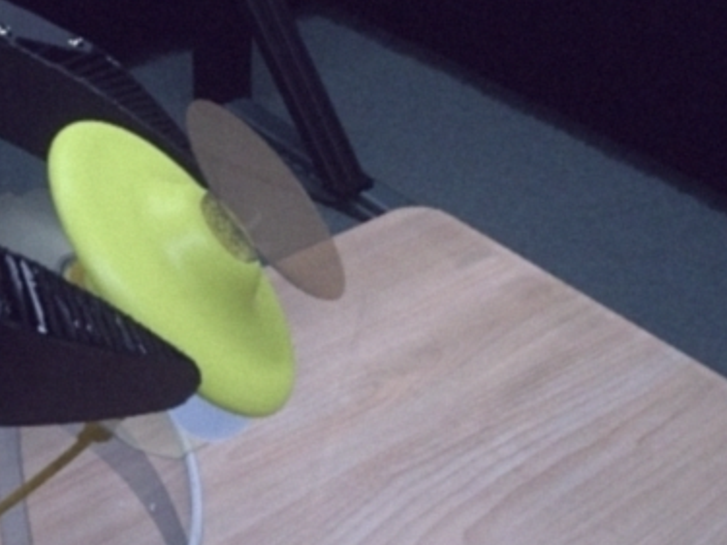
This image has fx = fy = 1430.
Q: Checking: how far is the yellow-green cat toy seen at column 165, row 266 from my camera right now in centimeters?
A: about 33.5 cm
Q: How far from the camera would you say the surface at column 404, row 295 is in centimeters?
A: about 90.0 cm
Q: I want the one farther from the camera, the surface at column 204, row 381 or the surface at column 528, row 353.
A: the surface at column 528, row 353
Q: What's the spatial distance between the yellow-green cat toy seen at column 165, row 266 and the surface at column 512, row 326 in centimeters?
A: about 56.2 cm
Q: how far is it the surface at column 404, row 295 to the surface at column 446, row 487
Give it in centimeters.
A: about 17.6 cm
